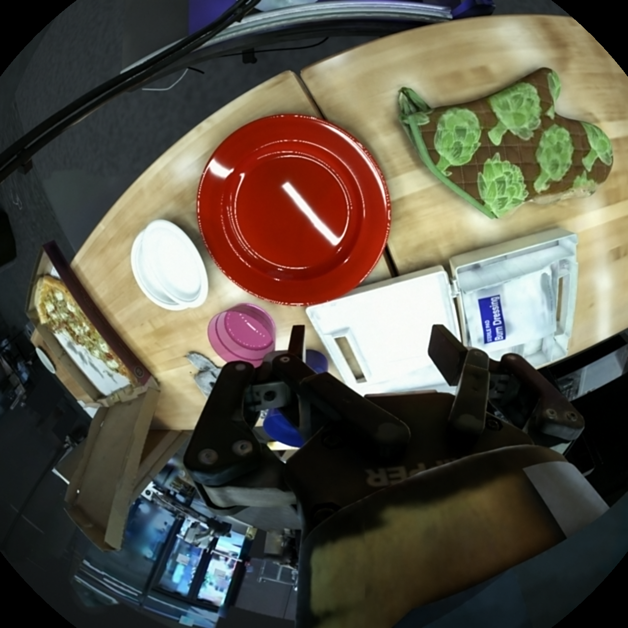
> How far away does the white oval plate at pixel [185, 276] sit from the point where this was shot?
A. 268 millimeters
B. 398 millimeters
B.
> Need to know the nearer one: the cardboard pizza box at pixel [128, 439] or the surface at [310, 317].
A. the cardboard pizza box at pixel [128, 439]
B. the surface at [310, 317]
B.
> hey which is further back, the red plate at pixel [277, 188] or the surface at [327, 360]
A. the red plate at pixel [277, 188]
B. the surface at [327, 360]
B.
> Which of these is closer to the viewer: the surface at [544, 156] or the surface at [131, 407]?
A. the surface at [131, 407]
B. the surface at [544, 156]
B.
> Guess how far the surface at [340, 364] is from the lens.
A. 454 millimeters
B. 713 millimeters
C. 289 millimeters
D. 184 millimeters
A.
> Between the white oval plate at pixel [185, 276] and the surface at [377, 460], what's the distance?
A. 412 millimeters
B. 622 millimeters
A.
> distance camera the surface at [377, 460]
A. 35 millimeters
B. 19 millimeters
C. 66 millimeters
D. 10 millimeters
C.
